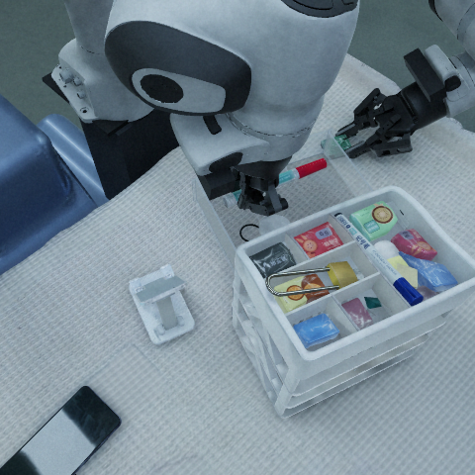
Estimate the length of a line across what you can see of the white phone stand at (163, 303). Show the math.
Physical size ≈ 6.6 cm
Edge pixels: (140, 314), (181, 296)
Apparent size = √((181 − 140)² + (314 − 296)²) = 45 px
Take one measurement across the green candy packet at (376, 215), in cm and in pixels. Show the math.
Physical size ≈ 4.0 cm
Edge pixels: (372, 204), (385, 235)
Apparent size = √((385 − 372)² + (235 − 204)²) = 34 px
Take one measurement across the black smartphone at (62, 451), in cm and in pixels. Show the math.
Physical size ≈ 7.5 cm
Edge pixels: (39, 428), (80, 469)
Apparent size = √((80 − 39)² + (469 − 428)²) = 58 px
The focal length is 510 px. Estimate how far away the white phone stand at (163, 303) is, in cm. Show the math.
Distance = focal length × physical size ÷ apparent size = 510 × 6.6 ÷ 45 = 74.8 cm
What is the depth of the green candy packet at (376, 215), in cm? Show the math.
Distance = focal length × physical size ÷ apparent size = 510 × 4.0 ÷ 34 = 60.0 cm
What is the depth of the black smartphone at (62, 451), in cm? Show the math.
Distance = focal length × physical size ÷ apparent size = 510 × 7.5 ÷ 58 = 65.9 cm
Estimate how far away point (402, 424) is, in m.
0.669
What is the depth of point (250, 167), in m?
0.498
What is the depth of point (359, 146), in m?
0.871
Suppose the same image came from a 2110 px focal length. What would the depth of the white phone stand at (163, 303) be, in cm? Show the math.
Distance = focal length × physical size ÷ apparent size = 2110 × 6.6 ÷ 45 = 309.5 cm
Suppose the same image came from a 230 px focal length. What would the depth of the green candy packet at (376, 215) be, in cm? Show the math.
Distance = focal length × physical size ÷ apparent size = 230 × 4.0 ÷ 34 = 27.1 cm
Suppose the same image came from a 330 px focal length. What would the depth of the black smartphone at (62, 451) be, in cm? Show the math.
Distance = focal length × physical size ÷ apparent size = 330 × 7.5 ÷ 58 = 42.7 cm
